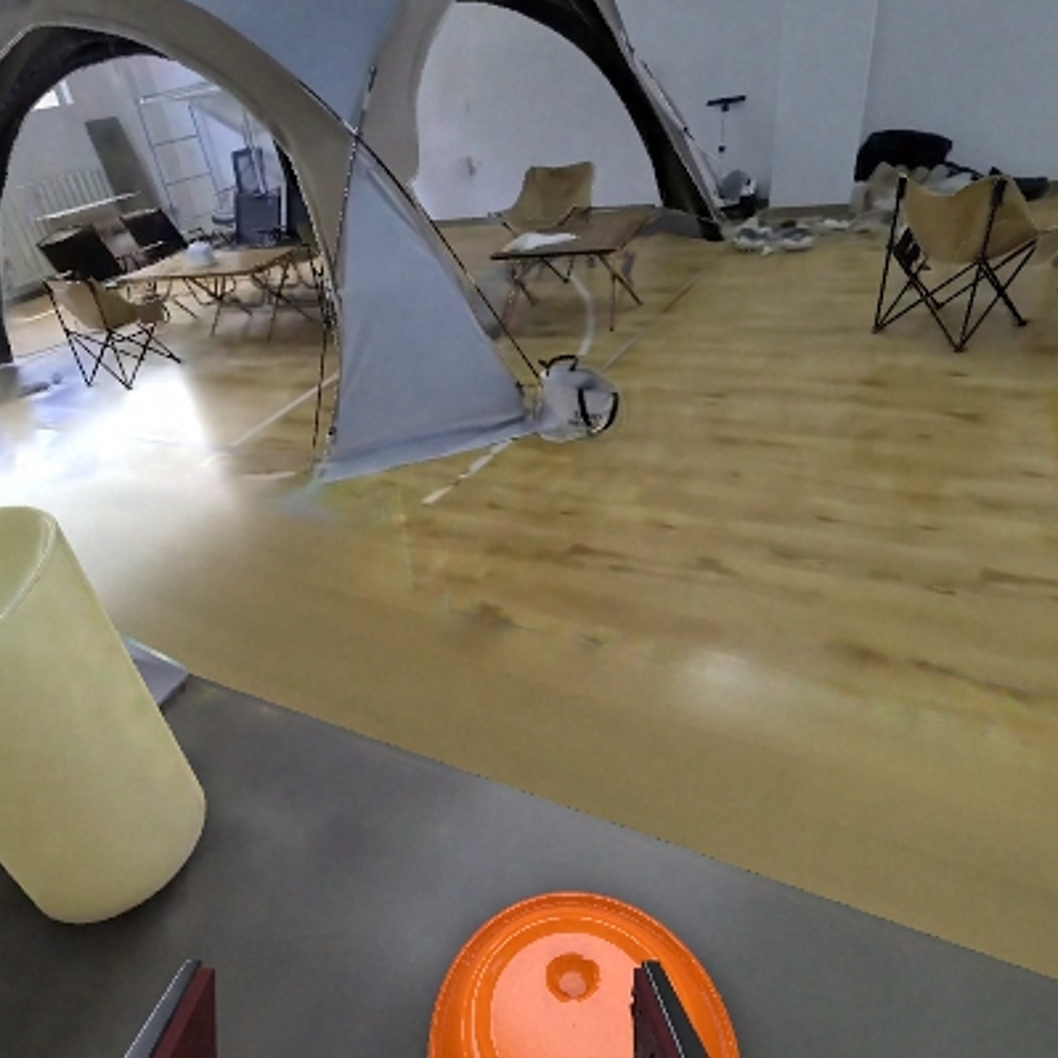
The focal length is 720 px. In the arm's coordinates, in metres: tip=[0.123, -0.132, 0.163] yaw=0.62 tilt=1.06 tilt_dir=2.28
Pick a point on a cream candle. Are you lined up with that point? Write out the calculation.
Cream candle: at (6, 632)
Where the gripper would land if it went straight down: below the picture
Offset right in the picture ~ -0.122 m
Offset up in the picture ~ 0.094 m
Picture right, in the arm's axes = (cos(yaw), sin(yaw)) = (cos(0.62), sin(0.62)) = (0.814, 0.581)
Picture up, in the arm's axes = (-sin(yaw), cos(yaw)) = (-0.581, 0.814)
Move = offset right * picture right + offset up * picture up = -0.122 * (0.814, 0.581) + 0.094 * (-0.581, 0.814) = (-0.154, 0.006) m
Goal = tip + move = (0.123, -0.132) + (-0.154, 0.006) = (-0.031, -0.126) m
Length of the move = sqrt((-0.154)**2 + 0.006**2) = 0.154 m
Lined up (within 0.02 m)? 0.154 >= 0.02, so no
